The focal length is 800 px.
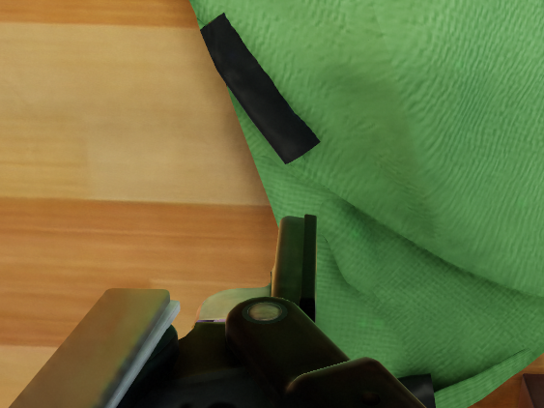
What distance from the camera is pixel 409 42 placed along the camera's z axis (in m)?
0.212

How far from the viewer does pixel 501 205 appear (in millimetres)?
246

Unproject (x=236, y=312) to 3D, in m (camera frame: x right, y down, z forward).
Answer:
(-0.005, 0.016, 0.118)

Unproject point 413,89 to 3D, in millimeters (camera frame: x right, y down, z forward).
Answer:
(39, -31, 218)

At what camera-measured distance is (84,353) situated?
0.101 meters

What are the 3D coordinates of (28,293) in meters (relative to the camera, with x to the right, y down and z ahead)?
(-0.088, 0.032, 0.290)

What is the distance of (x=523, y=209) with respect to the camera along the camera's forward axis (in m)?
0.249

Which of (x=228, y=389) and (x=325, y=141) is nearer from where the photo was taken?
(x=228, y=389)

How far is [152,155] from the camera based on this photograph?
0.877 feet

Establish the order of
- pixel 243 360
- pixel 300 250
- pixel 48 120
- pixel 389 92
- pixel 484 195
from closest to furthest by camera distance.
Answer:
1. pixel 243 360
2. pixel 300 250
3. pixel 389 92
4. pixel 484 195
5. pixel 48 120

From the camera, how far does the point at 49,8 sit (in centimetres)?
25.1

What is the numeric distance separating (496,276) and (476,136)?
0.051 meters

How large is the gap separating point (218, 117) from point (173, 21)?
0.110 feet

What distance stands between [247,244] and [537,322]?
10.4 cm

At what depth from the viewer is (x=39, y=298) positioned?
29.1 cm

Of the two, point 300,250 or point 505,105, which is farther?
point 505,105

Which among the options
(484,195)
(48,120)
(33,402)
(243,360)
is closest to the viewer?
(33,402)

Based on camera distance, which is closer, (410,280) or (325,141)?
(325,141)

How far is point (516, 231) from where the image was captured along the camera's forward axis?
0.823ft

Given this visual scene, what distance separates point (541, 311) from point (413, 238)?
0.190ft

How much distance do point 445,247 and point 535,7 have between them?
0.079m

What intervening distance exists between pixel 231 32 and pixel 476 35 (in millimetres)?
69

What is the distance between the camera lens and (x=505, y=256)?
25.3 cm
